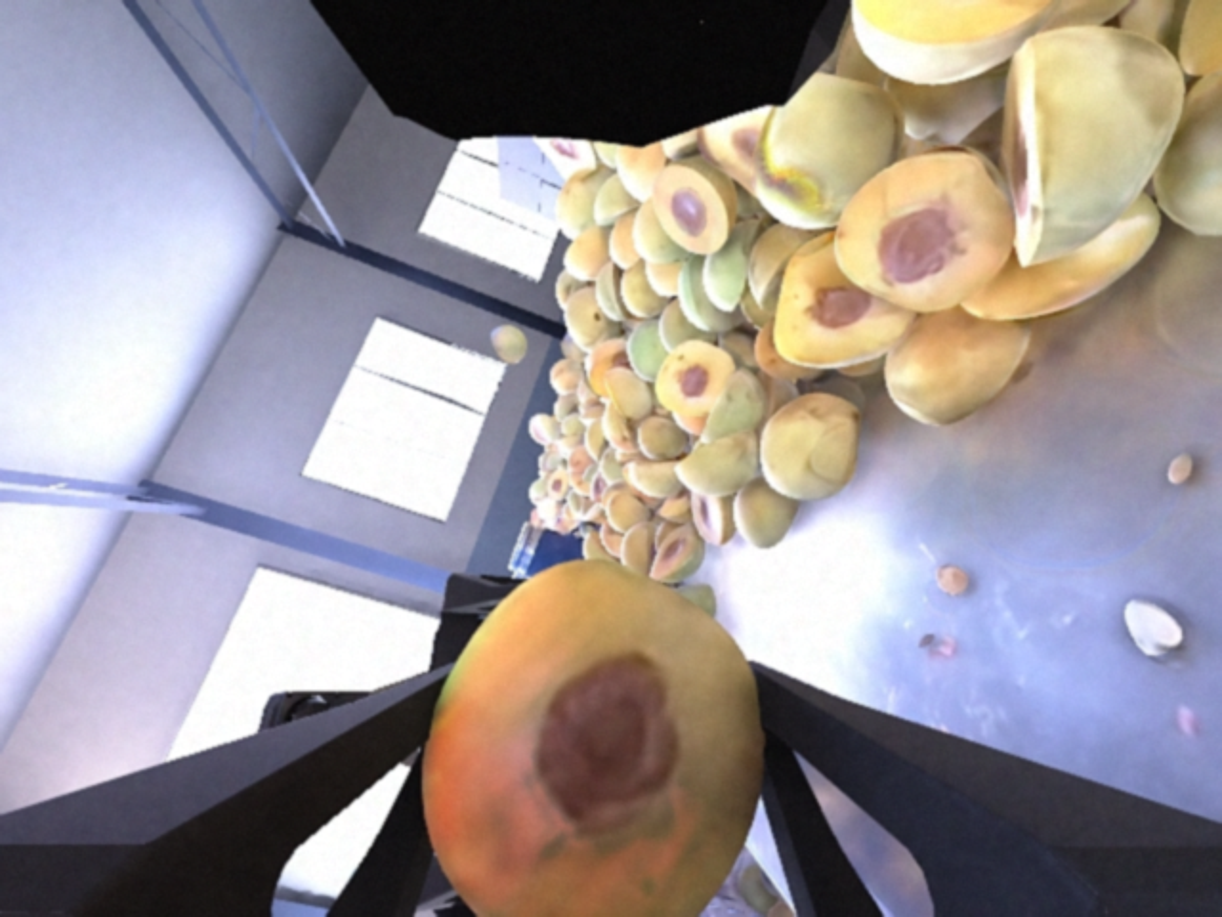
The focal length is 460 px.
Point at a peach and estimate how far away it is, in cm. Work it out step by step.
Pixel: (657, 786)
Edges: (429, 737), (765, 737)
Apparent size = 765 − 429 = 336 px
Real size ≈ 6.6 cm
Distance from the camera = focal length × real size ÷ apparent size = 460 × 6.6 ÷ 336 = 9.0 cm
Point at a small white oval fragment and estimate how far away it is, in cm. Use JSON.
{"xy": [1148, 619], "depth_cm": 13.1}
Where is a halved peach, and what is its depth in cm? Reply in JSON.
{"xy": [673, 562], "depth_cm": 44.8}
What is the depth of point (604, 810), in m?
0.086
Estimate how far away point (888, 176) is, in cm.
18.3
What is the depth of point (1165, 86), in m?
0.125
